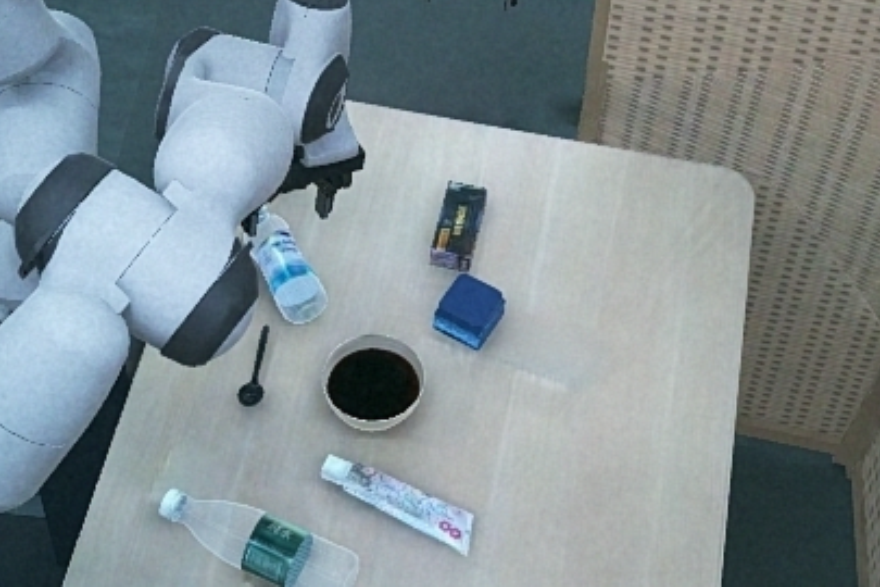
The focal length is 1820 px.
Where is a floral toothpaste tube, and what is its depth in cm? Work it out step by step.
Pixel: (420, 507)
Opposite edges: (350, 471), (469, 535)
Size in pixels = sqrt((469 - 350)^2 + (535 - 471)^2) = 135 px
Real size: about 15.0 cm
Distance from the camera = focal length * real size / size in pixels = 1820 * 15.0 / 135 = 202.2 cm
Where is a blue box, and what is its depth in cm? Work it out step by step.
Pixel: (457, 311)
Opposite edges: (455, 338), (484, 282)
Size in pixels = sqrt((484 - 455)^2 + (338 - 282)^2) = 63 px
Real size: about 7.5 cm
Distance from the camera = focal length * real size / size in pixels = 1820 * 7.5 / 63 = 216.7 cm
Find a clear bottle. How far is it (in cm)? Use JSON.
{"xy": [294, 277], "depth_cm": 214.1}
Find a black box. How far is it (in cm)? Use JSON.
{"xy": [453, 235], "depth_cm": 223.9}
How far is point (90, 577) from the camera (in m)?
1.94
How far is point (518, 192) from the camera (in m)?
2.33
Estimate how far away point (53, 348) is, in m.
1.45
